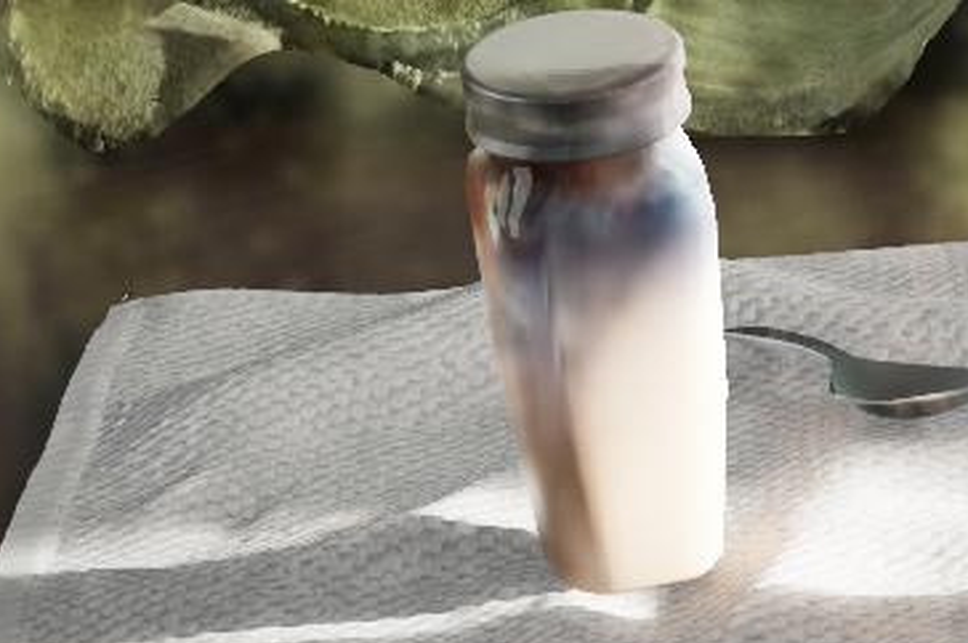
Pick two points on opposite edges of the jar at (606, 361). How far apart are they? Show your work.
Physical size ≈ 4.5 cm
Opposite edges: (500, 380), (722, 342)
Apparent size = √((722 - 500)² + (380 - 342)²) = 225 px
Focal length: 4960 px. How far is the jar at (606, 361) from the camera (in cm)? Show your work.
Depth = focal length · physical size / apparent size = 4960 · 4.5 / 225 = 99.2 cm
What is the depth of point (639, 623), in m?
0.940
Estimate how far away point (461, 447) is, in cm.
103.5
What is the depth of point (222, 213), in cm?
120.8
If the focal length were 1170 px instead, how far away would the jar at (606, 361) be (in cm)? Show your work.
Depth = focal length · physical size / apparent size = 1170 · 4.5 / 225 = 23.4 cm
